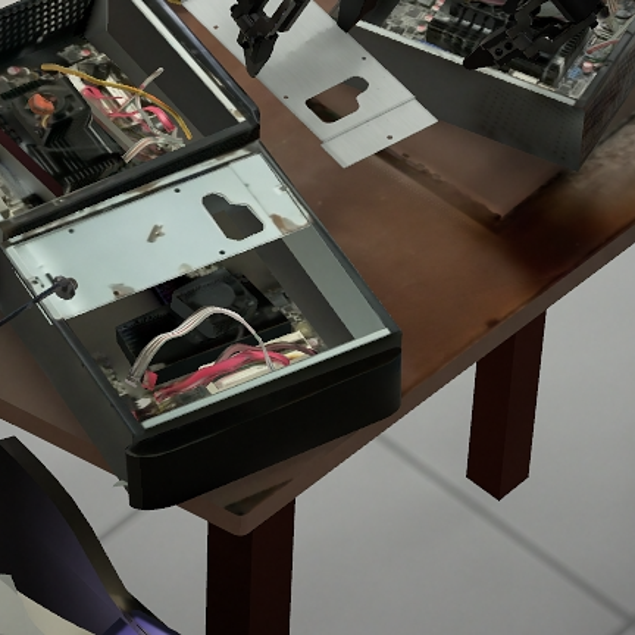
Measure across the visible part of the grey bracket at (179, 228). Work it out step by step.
Real span ≈ 18.3 cm
Opposite edges: (38, 283), (284, 189)
Span in pixels = √((284 − 38)² + (283 − 189)²) = 263 px
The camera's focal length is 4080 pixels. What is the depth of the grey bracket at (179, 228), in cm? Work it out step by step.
Depth = focal length × real span ÷ span in pixels = 4080 × 18.3 ÷ 263 = 283.9 cm
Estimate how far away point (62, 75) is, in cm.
284.5
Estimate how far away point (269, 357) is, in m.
2.628
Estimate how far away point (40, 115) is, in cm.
278.8
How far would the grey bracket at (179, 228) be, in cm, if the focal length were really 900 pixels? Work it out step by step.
Depth = focal length × real span ÷ span in pixels = 900 × 18.3 ÷ 263 = 62.6 cm
